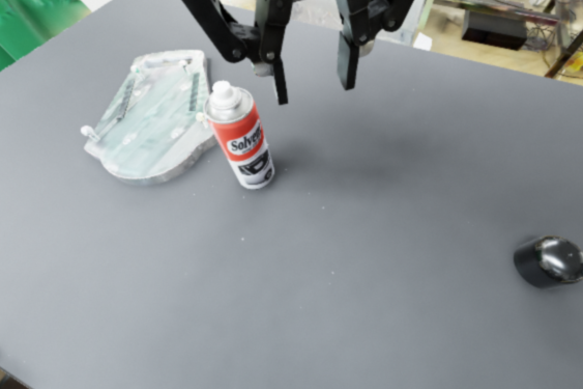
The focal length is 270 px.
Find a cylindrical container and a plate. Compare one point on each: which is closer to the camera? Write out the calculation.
Cylindrical container: at (241, 112), depth: about 26.9 cm
Plate: at (158, 144), depth: about 39.8 cm
Comparison: 26.9 < 39.8
Answer: cylindrical container
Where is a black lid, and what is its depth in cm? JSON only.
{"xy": [545, 257], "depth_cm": 28.8}
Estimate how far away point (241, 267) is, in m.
0.326
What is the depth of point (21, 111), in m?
0.461
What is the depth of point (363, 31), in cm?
16.5
